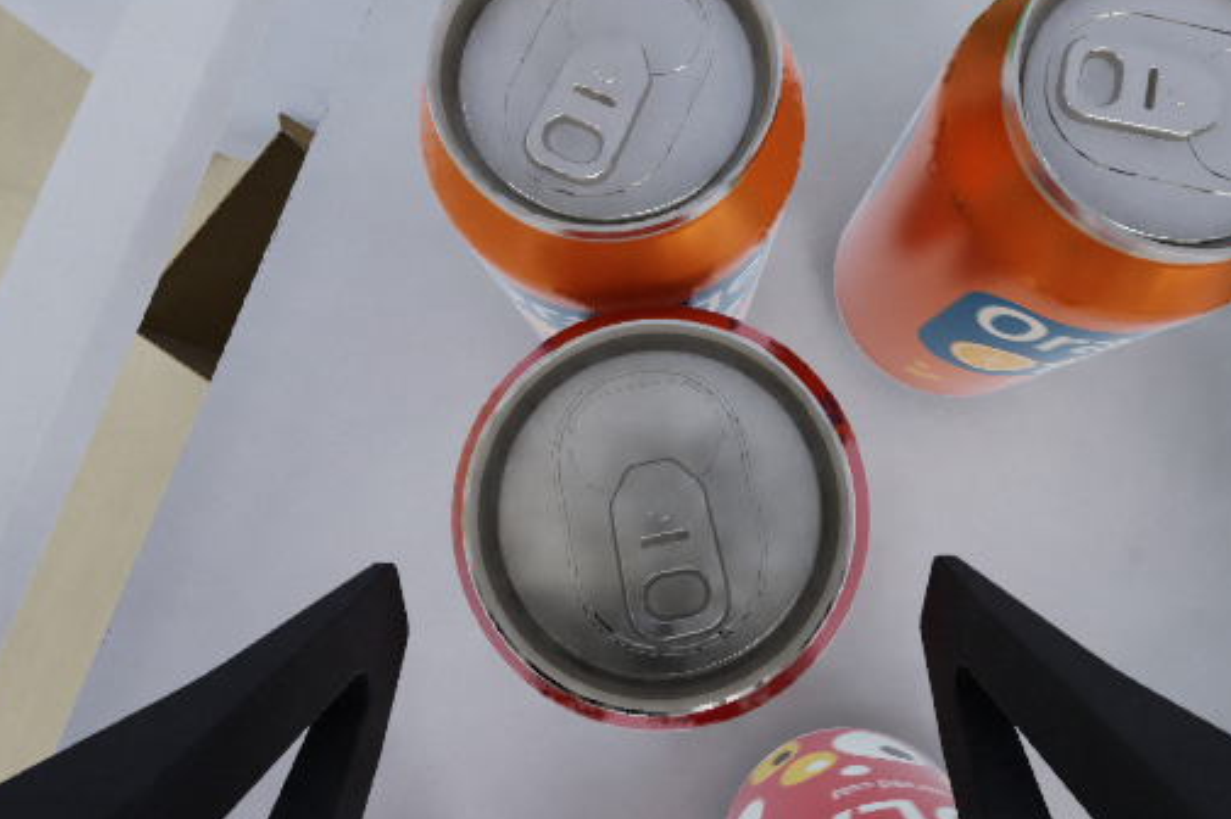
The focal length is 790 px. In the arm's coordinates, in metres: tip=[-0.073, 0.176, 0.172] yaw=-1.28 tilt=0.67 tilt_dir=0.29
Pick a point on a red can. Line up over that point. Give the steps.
Red can: at (698, 459)
Spot straight below the gripper: (668, 551)
Error right in the picture ≈ 0.004 m
Error up in the picture ≈ 0.018 m
Picture right, in the arm's axes = (cos(yaw), sin(yaw)) = (cos(-1.28), sin(-1.28)) = (0.287, -0.958)
Picture up, in the arm's axes = (-sin(yaw), cos(yaw)) = (0.958, 0.287)
Move = error right × picture right + error up × picture up = 0.004 × (0.287, -0.958) + 0.018 × (0.958, 0.287) = (0.018, 0.001) m
Target = tip + move = (-0.073, 0.176) + (0.018, 0.001) = (-0.055, 0.177) m
Distance to move = √(0.018² + 0.001²) = 0.018 m
Lined up before the move (within 0.02 m)? 0.018 < 0.02, so yes
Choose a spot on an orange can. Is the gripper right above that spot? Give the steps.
Orange can: at (615, 101)
Spot straight below the gripper: (668, 551)
Error right in the picture ≈ -0.010 m
Error up in the picture ≈ 0.073 m
Picture right, in the arm's axes = (cos(yaw), sin(yaw)) = (cos(-1.28), sin(-1.28)) = (0.287, -0.958)
Picture up, in the arm's axes = (-sin(yaw), cos(yaw)) = (0.958, 0.287)
Move = error right × picture right + error up × picture up = -0.010 × (0.287, -0.958) + 0.073 × (0.958, 0.287) = (0.067, 0.031) m
Target = tip + move = (-0.073, 0.176) + (0.067, 0.031) = (-0.006, 0.207) m
Distance to move = √(0.067² + 0.031²) = 0.074 m
Lined up (within 0.02 m)? 0.074 ≥ 0.02, so no
